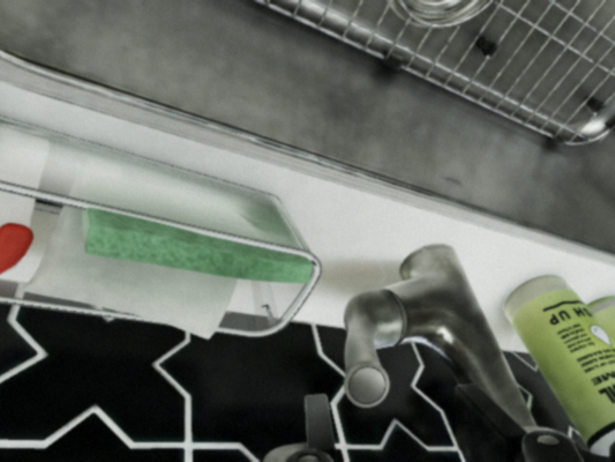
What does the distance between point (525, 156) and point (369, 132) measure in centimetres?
25.4

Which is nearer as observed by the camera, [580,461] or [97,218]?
[580,461]

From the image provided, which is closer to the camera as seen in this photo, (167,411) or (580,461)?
(580,461)

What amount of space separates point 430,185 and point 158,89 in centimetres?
20.5

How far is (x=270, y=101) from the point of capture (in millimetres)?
331

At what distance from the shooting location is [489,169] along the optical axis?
0.446m

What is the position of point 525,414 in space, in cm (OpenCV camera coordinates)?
(12.8, 10.8, 27.4)

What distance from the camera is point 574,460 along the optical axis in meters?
0.104

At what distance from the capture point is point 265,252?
23.7 centimetres

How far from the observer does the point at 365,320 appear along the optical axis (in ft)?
0.868

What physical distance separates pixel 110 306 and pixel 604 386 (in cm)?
34.0

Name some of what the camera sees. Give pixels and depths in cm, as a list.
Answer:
- green sponge (117, 230): 19.2 cm
- sink bottom grid (599, 105): 57.9 cm
- faucet (435, 303): 30.7 cm
- taller green bottle (577, 343): 36.4 cm

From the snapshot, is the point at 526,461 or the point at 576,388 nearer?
the point at 526,461

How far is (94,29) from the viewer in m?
0.287

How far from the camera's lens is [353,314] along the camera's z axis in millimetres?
278

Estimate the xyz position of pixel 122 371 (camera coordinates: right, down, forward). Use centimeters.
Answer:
(-11.4, 8.6, 29.1)

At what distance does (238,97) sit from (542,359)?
31.6 cm

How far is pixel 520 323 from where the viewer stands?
0.407 meters
